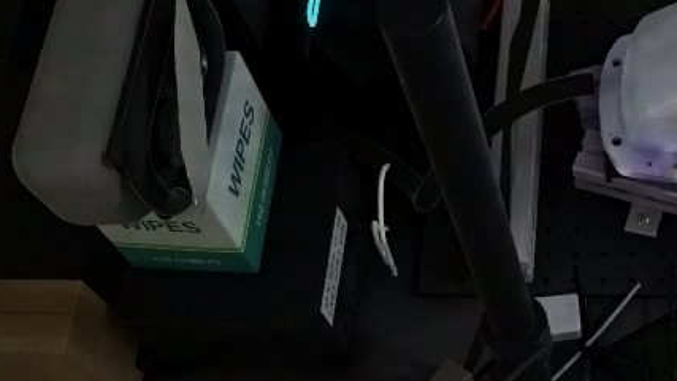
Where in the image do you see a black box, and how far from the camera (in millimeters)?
(292, 305), 901 millimeters

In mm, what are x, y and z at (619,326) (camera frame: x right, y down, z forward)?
(238, 115, 922)

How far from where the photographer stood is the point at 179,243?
89.7 cm

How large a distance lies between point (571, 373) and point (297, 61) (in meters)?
0.357

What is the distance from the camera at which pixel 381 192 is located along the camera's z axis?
941 mm

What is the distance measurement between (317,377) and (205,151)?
0.978 feet

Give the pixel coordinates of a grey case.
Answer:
[86, 99]

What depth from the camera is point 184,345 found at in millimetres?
973

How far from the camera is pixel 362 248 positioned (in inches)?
39.94

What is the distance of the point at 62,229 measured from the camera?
1098 mm

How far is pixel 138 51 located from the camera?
797 mm

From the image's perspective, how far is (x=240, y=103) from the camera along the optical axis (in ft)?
2.930

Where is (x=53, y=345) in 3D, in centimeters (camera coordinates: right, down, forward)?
(-21.9, 12.2, 90.6)

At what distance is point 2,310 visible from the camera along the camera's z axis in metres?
0.936
